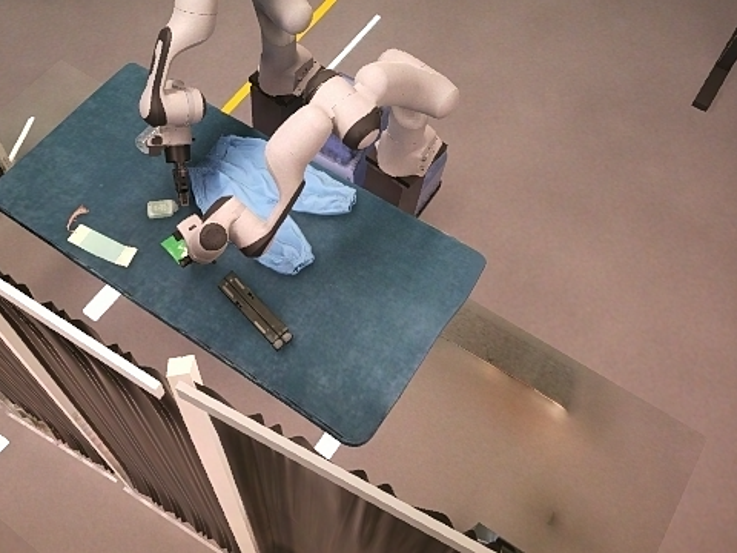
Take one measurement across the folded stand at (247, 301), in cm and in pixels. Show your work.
True span ≈ 27.2 cm
Edge pixels: (224, 276), (286, 344)
Span in the image = √((286 − 224)² + (344 − 276)²) = 92 px
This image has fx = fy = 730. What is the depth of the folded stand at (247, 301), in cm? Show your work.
Distance = focal length × true span ÷ span in the image = 730 × 27.2 ÷ 92 = 215.8 cm
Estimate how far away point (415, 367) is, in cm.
195.6
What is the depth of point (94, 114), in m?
2.386
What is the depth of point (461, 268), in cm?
210.4
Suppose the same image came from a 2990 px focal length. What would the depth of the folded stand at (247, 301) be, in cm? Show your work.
Distance = focal length × true span ÷ span in the image = 2990 × 27.2 ÷ 92 = 884.0 cm
